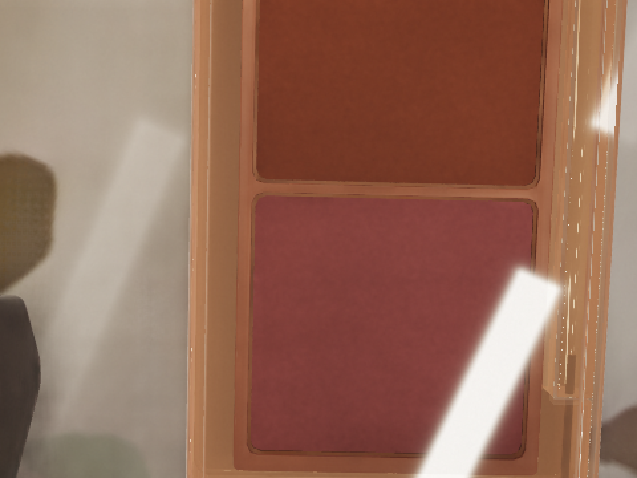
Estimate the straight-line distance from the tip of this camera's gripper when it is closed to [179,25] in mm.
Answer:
41

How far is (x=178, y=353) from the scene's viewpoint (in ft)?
0.382

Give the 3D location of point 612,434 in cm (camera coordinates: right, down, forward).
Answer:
(3.6, 2.4, 12.0)

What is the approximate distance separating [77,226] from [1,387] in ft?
0.099

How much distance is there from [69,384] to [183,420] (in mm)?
15

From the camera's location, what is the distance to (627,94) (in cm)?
11.5

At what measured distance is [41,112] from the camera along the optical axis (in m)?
0.113

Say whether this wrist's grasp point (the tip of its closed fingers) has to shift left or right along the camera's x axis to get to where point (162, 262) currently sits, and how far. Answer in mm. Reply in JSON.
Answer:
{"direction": "left", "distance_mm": 23}

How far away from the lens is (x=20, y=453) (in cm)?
9.4

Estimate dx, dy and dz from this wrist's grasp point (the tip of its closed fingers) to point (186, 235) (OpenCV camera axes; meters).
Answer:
(-0.020, -0.005, 0.022)

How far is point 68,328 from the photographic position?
0.379 ft

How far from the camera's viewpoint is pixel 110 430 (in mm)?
117

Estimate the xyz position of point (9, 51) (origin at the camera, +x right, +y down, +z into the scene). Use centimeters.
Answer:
(-3.6, -2.2, 11.2)

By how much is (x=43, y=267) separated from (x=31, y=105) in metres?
0.019

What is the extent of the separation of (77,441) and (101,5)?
0.172ft

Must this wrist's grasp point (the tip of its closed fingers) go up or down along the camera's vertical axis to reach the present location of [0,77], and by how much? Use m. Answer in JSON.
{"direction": "up", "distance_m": 0.024}

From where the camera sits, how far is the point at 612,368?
11.9 cm

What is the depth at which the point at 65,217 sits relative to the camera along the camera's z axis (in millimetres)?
114

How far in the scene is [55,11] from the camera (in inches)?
4.39

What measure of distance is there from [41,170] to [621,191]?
69 millimetres

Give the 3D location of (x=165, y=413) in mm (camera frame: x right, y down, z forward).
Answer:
(-19, 21, 117)
